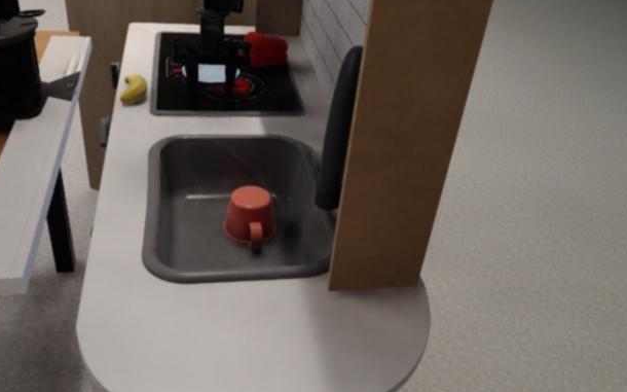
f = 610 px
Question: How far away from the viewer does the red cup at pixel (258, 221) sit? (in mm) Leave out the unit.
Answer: 644

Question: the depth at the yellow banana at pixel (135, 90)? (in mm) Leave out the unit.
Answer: 750

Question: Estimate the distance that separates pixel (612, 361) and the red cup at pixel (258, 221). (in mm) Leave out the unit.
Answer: 947

